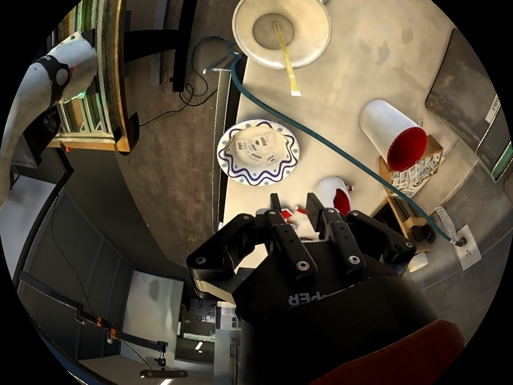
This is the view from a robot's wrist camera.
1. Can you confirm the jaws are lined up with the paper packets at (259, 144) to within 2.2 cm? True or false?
False.
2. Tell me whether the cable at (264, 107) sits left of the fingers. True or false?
True.
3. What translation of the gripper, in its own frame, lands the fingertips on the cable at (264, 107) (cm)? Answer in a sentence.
The gripper should go 2.4 cm to the left, 9.8 cm up and 11.6 cm forward.
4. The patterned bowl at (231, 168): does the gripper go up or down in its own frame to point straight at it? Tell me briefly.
Move down.
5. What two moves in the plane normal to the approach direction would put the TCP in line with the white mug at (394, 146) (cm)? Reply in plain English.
22.3 cm to the right and 5.7 cm up, then it's aligned.
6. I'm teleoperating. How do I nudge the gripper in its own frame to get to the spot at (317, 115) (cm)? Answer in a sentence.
7.2 cm to the right, 9.3 cm up and 16.1 cm forward to get there.
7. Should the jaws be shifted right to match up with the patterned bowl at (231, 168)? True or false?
False.
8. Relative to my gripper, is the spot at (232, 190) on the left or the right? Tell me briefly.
Left, I think.
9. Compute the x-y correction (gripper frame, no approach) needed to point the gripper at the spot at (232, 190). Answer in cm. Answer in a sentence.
It's 9.5 cm to the left and 8.3 cm down in the gripper's frame.
